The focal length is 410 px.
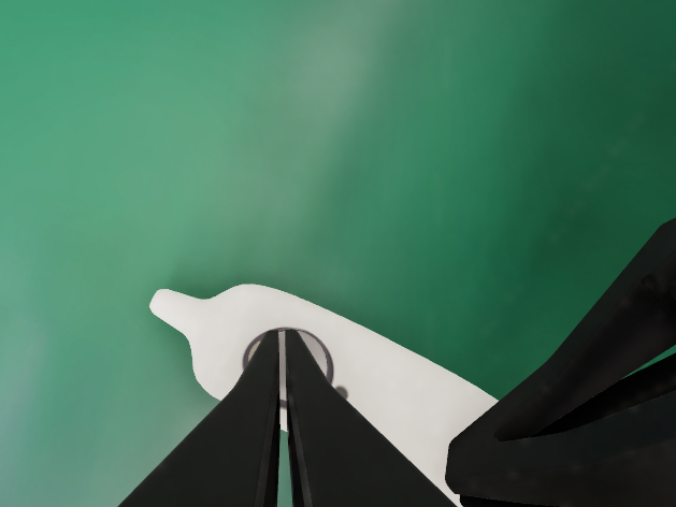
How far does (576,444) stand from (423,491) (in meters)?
0.044

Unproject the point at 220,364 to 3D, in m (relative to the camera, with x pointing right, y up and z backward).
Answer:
(-0.033, -0.030, -0.109)

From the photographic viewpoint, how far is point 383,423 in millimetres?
113

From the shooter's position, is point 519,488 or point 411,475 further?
point 519,488

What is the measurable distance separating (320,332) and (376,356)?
0.054 ft

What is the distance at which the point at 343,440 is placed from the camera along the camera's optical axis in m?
0.062

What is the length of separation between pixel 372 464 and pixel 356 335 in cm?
6.3

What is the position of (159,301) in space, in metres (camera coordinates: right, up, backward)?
(-0.053, -0.014, -0.113)

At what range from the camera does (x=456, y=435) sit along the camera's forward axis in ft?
0.376

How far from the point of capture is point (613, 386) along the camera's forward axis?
0.369 ft

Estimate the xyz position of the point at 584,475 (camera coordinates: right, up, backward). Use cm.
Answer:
(4.0, -3.8, -7.8)

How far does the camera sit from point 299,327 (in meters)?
0.116

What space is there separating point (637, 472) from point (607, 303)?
0.043 meters

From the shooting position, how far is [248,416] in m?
0.067

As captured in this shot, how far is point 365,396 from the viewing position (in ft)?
0.377

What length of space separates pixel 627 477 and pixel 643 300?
43 millimetres

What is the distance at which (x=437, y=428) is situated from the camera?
0.114 metres

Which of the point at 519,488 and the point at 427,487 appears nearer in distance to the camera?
the point at 427,487

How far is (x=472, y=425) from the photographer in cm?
11.3
